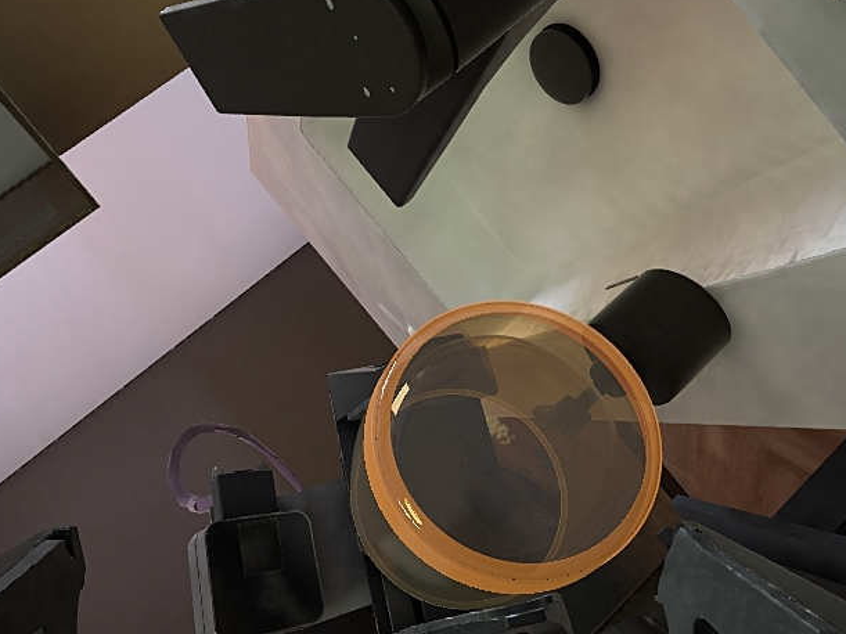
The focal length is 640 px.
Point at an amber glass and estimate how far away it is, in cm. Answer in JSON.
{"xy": [532, 429], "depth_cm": 13.6}
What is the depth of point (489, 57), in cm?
20.0
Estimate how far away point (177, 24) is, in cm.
22.5
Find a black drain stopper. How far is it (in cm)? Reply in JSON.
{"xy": [555, 76], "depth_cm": 53.8}
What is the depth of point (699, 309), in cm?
37.3
